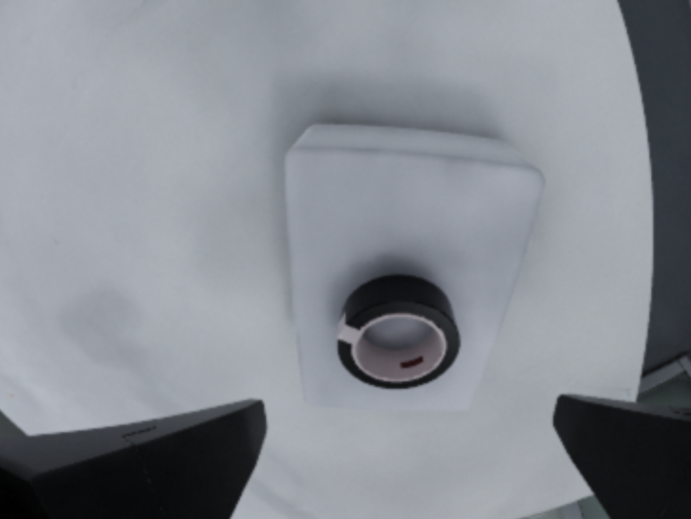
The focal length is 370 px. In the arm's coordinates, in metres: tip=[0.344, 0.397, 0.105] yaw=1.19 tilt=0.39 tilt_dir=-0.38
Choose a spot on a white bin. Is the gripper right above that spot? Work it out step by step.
White bin: at (440, 221)
Going straight down, the gripper lands at: (401, 273)
Offset right in the picture ≈ 0.015 m
Offset up in the picture ≈ 0.024 m
Picture right, in the arm's axes = (cos(yaw), sin(yaw)) = (cos(1.19), sin(1.19)) = (0.372, 0.928)
Picture up, in the arm's axes = (-sin(yaw), cos(yaw)) = (-0.928, 0.372)
Move = offset right · picture right + offset up · picture up = 0.015 · (0.372, 0.928) + 0.024 · (-0.928, 0.372) = (-0.017, 0.023) m
New position = tip + move = (0.344, 0.397) + (-0.017, 0.023) = (0.327, 0.420) m
Length of the move = √((-0.017)² + 0.023²) = 0.029 m
Lined up (within 0.02 m)? 0.029 ≥ 0.02, so no
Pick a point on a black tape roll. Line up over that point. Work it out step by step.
Black tape roll: at (372, 304)
Going straight down, the gripper lands at: (401, 273)
Offset right in the picture ≈ -0.013 m
Offset up in the picture ≈ -0.003 m
Picture right, in the arm's axes = (cos(yaw), sin(yaw)) = (cos(1.19), sin(1.19)) = (0.372, 0.928)
Picture up, in the arm's axes = (-sin(yaw), cos(yaw)) = (-0.928, 0.372)
Move = offset right · picture right + offset up · picture up = -0.013 · (0.372, 0.928) + (-0.003) · (-0.928, 0.372) = (-0.002, -0.013) m
New position = tip + move = (0.344, 0.397) + (-0.002, -0.013) = (0.342, 0.384) m
Length of the move = √((-0.002)² + (-0.013)²) = 0.013 m
Lined up before the move (within 0.02 m)? 0.013 < 0.02, so yes
